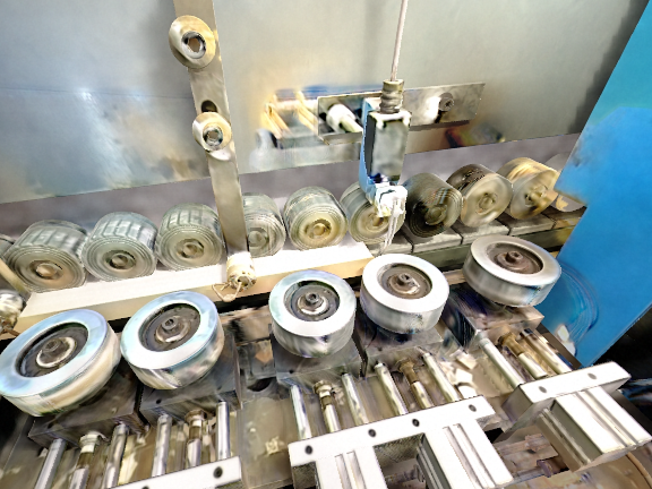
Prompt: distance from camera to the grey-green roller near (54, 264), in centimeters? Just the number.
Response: 24.1

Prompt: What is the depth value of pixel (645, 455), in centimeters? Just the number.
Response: 40.7

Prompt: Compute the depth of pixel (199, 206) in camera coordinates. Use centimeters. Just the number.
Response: 27.9

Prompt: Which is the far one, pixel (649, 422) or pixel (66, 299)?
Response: pixel (649, 422)

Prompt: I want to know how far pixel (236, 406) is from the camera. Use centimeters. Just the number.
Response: 27.0

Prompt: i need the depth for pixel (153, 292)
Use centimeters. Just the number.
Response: 25.5

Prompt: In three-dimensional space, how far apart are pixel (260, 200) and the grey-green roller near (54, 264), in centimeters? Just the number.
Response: 19.1

